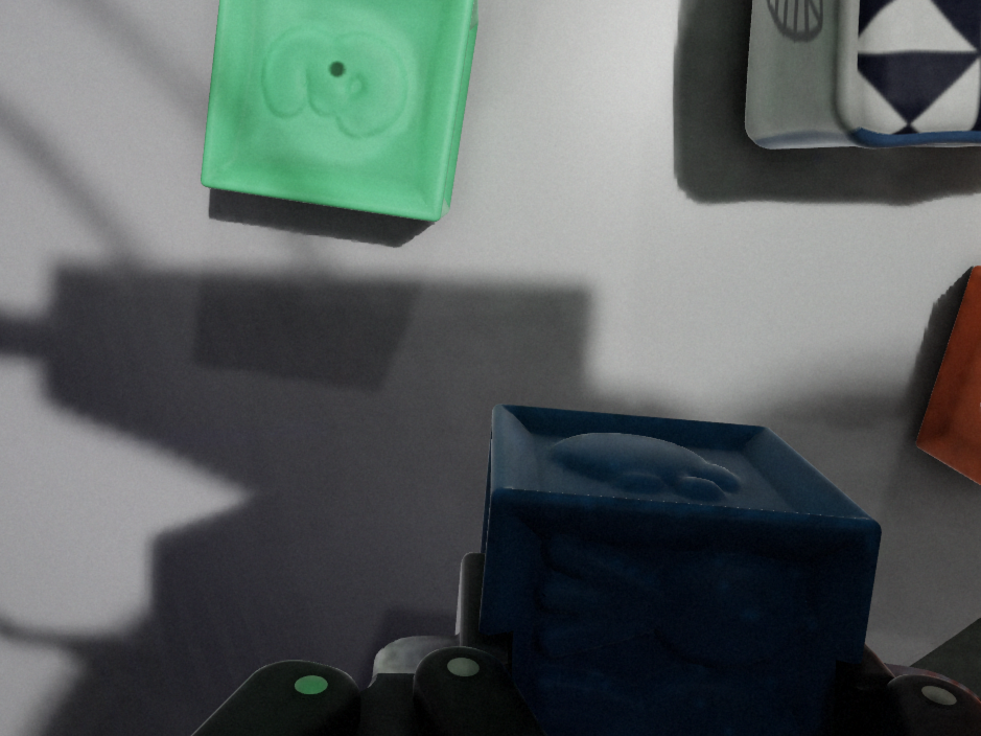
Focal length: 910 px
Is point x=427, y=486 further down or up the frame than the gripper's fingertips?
up

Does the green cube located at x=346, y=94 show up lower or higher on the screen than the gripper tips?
higher

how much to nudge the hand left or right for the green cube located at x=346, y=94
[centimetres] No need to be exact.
left by 5 cm

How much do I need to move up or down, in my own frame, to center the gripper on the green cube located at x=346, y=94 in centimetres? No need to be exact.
up by 9 cm

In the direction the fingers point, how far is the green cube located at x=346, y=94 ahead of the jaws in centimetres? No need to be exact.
5 cm

